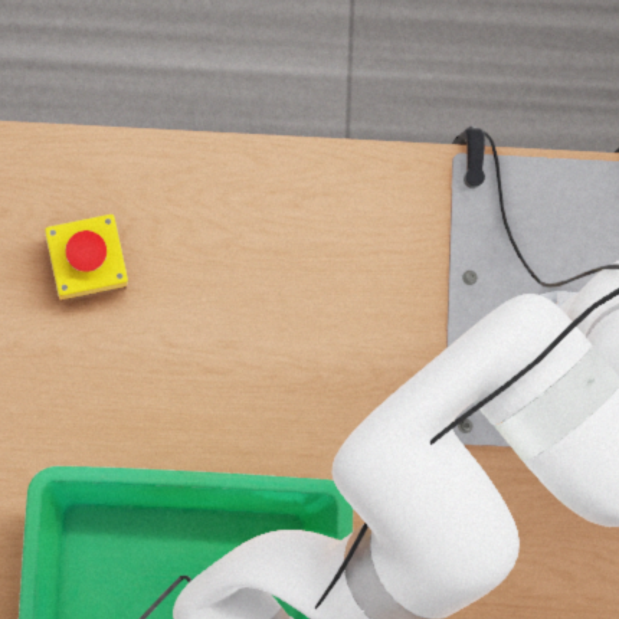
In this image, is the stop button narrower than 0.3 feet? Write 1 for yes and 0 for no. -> 1
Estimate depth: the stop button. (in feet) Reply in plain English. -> Somewhere near 6.0 feet.
